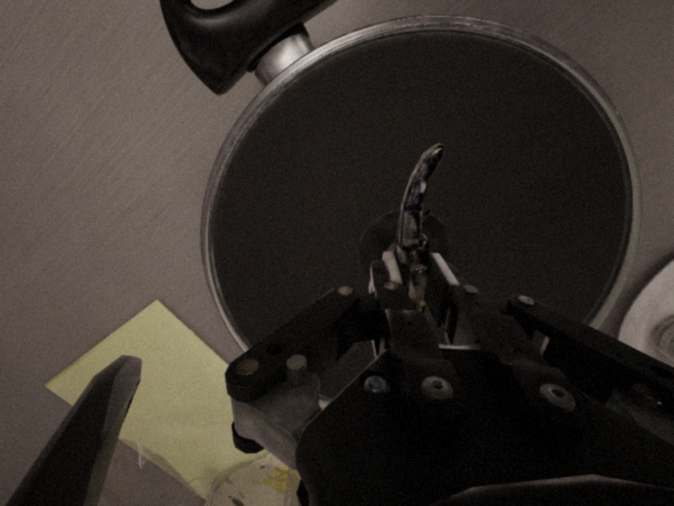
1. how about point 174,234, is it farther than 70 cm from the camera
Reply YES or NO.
NO
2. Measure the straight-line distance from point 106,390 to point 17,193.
38.3 cm
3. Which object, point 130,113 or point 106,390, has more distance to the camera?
point 130,113
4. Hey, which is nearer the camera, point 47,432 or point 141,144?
point 141,144
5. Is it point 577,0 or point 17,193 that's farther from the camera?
point 17,193
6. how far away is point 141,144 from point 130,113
2.4 cm
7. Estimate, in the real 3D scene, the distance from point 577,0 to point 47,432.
72.4 cm
